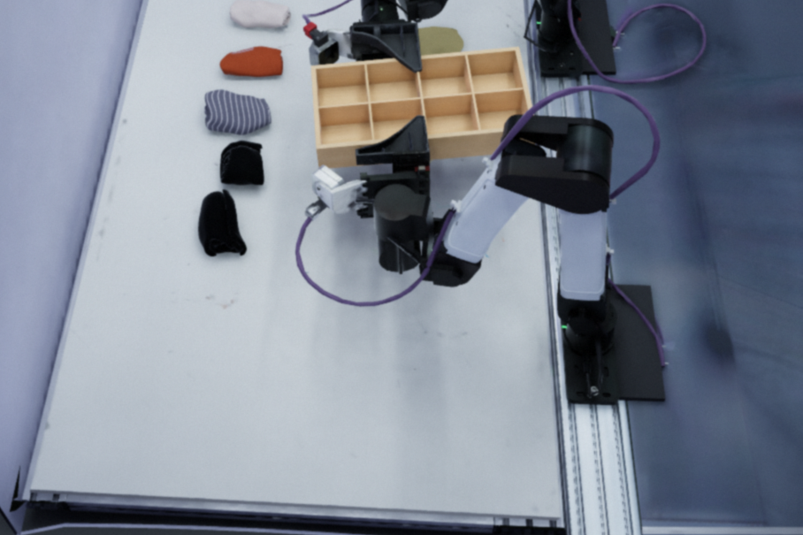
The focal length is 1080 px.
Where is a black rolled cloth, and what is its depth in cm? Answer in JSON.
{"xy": [221, 238], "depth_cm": 159.8}
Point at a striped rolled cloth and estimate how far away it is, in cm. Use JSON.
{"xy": [245, 115], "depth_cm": 175.4}
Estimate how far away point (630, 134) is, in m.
1.746
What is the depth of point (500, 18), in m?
1.926
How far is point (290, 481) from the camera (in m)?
1.411
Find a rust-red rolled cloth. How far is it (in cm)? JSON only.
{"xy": [263, 57], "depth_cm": 184.1}
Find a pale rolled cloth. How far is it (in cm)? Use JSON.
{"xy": [242, 8], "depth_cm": 191.2}
